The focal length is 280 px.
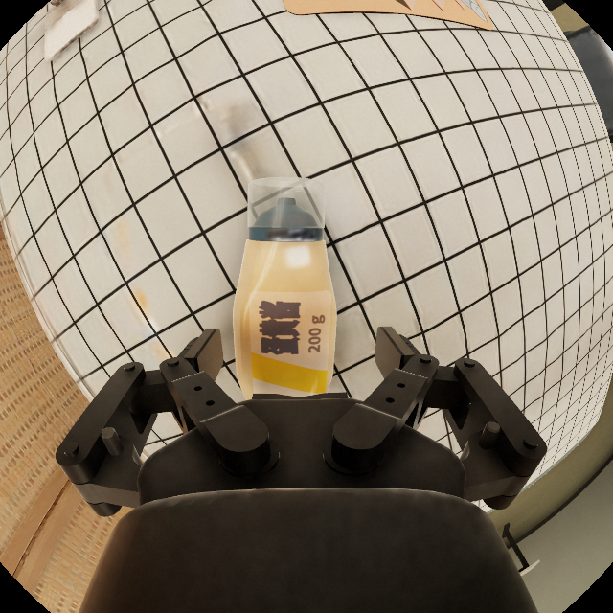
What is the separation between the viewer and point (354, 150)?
0.165 m

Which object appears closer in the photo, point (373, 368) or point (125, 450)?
point (125, 450)

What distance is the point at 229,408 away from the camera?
0.223ft

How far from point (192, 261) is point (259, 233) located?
0.070m

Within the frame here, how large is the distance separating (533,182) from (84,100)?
405mm

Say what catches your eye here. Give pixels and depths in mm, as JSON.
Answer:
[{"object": "mayonnaise bottle", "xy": [297, 350], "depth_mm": 163}]

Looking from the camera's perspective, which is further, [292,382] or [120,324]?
[120,324]

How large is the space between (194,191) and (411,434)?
18.6 centimetres

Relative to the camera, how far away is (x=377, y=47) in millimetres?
139

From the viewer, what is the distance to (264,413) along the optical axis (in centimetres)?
7.6

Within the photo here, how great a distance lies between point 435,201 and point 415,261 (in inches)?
1.92

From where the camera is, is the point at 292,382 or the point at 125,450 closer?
the point at 125,450

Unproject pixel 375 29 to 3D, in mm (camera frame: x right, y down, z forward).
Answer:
(54, -216, 131)

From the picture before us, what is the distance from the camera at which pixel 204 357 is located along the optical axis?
0.380ft

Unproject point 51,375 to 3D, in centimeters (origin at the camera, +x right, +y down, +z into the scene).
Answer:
(-48.4, 13.2, 35.0)

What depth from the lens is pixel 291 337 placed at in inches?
6.32

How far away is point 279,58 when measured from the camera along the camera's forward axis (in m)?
0.139

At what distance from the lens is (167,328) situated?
7.65 inches
